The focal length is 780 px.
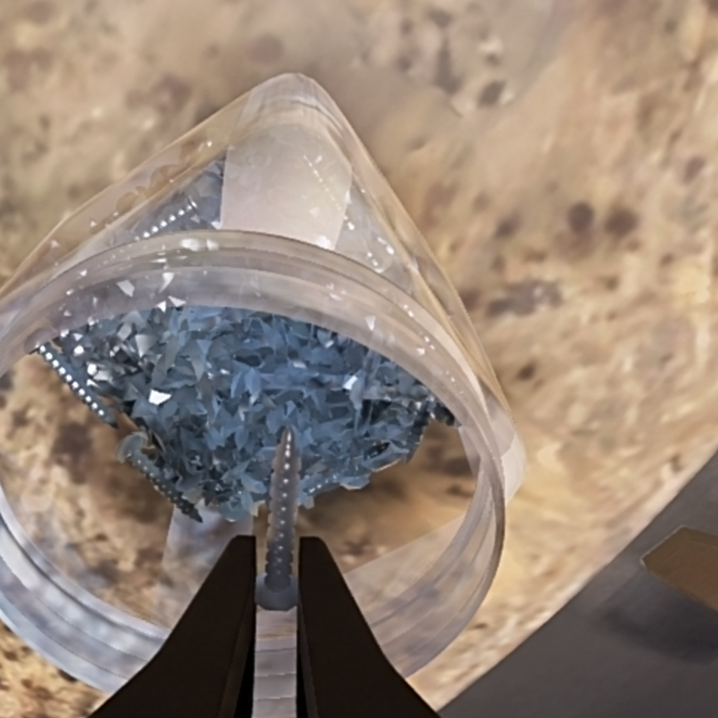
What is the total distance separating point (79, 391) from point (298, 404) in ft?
0.160

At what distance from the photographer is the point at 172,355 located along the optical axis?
0.161m

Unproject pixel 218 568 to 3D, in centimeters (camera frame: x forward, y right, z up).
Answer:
(9.5, -1.7, -2.6)

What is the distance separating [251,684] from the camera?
9.8 cm

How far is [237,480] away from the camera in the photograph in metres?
0.186

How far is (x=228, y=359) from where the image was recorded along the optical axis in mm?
167

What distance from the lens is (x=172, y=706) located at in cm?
6.5

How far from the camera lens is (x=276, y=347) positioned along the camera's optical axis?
0.538 feet

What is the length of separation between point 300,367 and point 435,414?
1.22 inches

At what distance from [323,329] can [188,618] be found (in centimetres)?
8.9

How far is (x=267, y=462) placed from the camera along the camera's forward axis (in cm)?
17.8

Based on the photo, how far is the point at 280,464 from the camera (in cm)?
9.7

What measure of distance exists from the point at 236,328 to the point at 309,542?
0.071 m

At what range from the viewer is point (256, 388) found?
6.51 inches

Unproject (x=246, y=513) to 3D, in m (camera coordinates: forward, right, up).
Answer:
(0.191, -0.027, -0.039)

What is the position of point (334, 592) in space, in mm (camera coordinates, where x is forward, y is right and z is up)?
(90, -3, -28)
